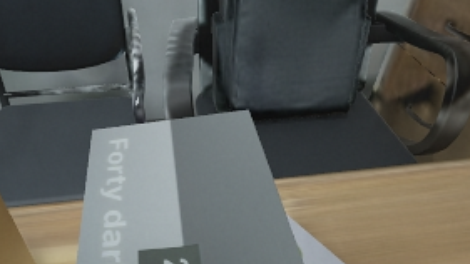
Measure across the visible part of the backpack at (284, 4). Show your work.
Actual span ~ 32.6 cm
Endpoints: (217, 4), (367, 4)
Apparent span = 367 - 217 = 150 px
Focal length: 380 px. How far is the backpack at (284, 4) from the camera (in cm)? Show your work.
Distance = focal length * actual span / apparent span = 380 * 32.6 / 150 = 82.6 cm
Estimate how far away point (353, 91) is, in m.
0.943
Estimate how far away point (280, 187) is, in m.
0.322
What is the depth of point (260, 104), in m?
0.896
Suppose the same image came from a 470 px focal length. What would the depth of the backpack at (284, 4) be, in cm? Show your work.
Distance = focal length * actual span / apparent span = 470 * 32.6 / 150 = 102.1 cm
